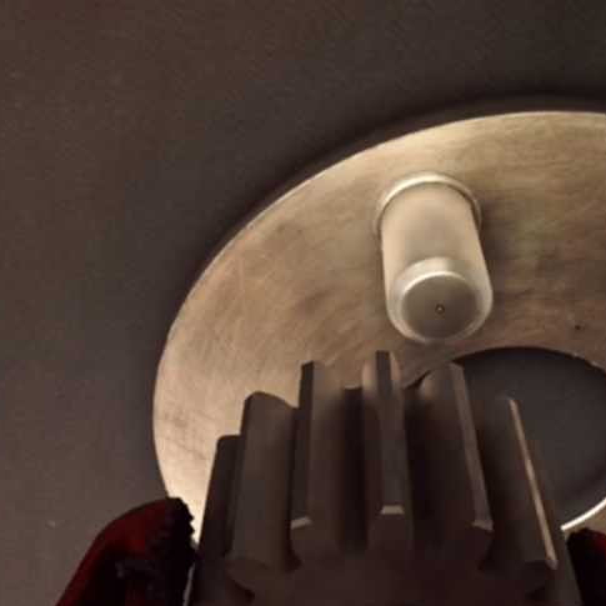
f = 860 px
[request] camera-to-point at [176, 325] minus camera-to-point at [18, 8]?
[reply] 2.0 centimeters
[request] Measured from the camera, is the point at [280, 501] farther than the point at [210, 327]?
[reply] no
[request] Say how far the point at [210, 327] is from the point at [280, 501].
[reply] 6.6 centimeters
[request] What depth would a depth sensor at the camera report for the point at [345, 586]?
[reply] 8.4 centimeters
